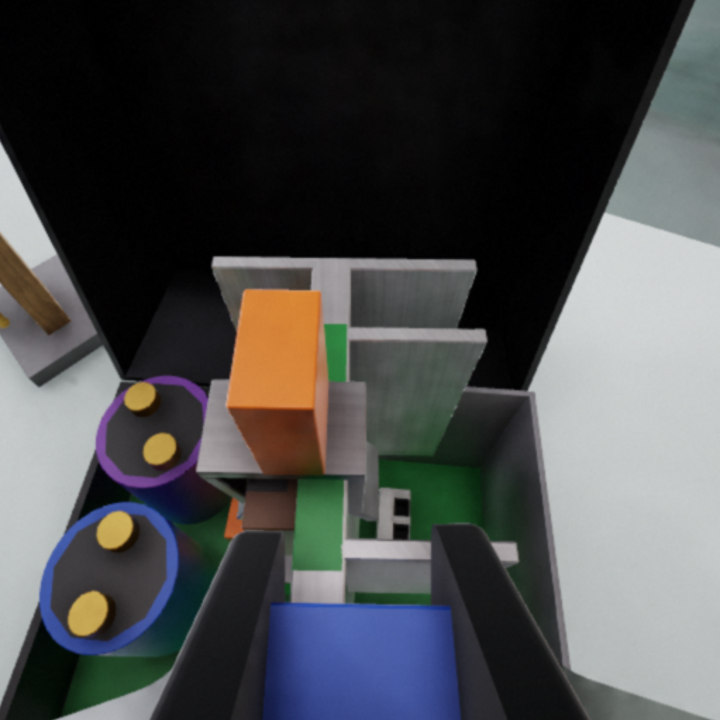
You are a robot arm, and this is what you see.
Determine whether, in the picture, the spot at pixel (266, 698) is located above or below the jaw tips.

In the picture, the spot at pixel (266, 698) is below the jaw tips.

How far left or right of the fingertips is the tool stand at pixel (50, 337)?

Roughly 17.1 cm to the left.

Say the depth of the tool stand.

29.6 cm, roughly.

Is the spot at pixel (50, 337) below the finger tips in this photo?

No.

